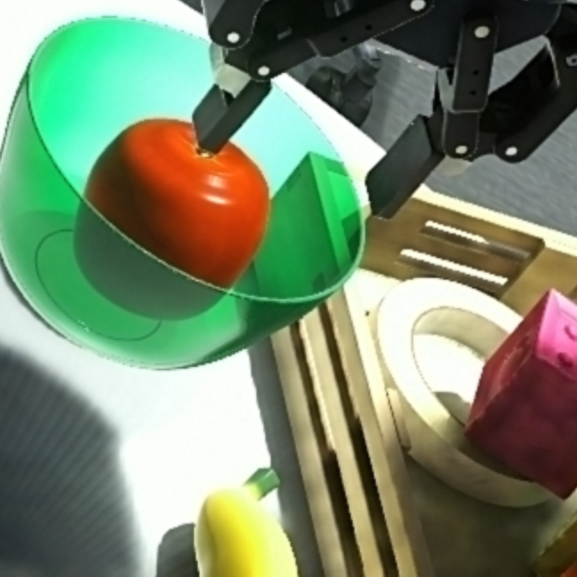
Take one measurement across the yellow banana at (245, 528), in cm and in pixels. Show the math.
True span ≈ 3.1 cm
Endpoints: (194, 538), (277, 522)
Span in pixels = √((277 − 194)² + (538 − 522)²) = 85 px
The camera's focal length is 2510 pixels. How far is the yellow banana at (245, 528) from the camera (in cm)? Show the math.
Distance = focal length × true span / span in pixels = 2510 × 3.1 / 85 = 91.5 cm
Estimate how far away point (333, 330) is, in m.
1.027
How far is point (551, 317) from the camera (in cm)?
105.1
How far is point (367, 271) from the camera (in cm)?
112.3
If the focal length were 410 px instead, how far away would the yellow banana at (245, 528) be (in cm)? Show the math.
Distance = focal length × true span / span in pixels = 410 × 3.1 / 85 = 15.0 cm
